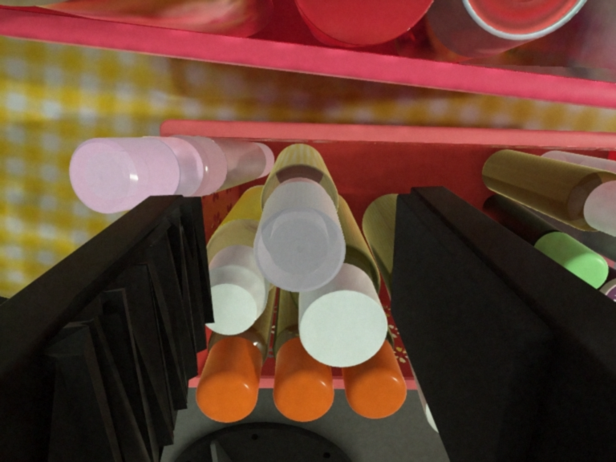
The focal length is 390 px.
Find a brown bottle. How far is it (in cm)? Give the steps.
Pixel: (544, 191)
Edges: (537, 210), (554, 158)
Size in pixels = sqrt((554 - 537)**2 + (210 - 158)**2) = 55 px
Actual size ~ 2.6 cm
Depth = focal length * actual size / size in pixels = 390 * 2.6 / 55 = 18.4 cm
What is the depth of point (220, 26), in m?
0.136
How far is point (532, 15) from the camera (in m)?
0.098
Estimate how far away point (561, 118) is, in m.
0.234
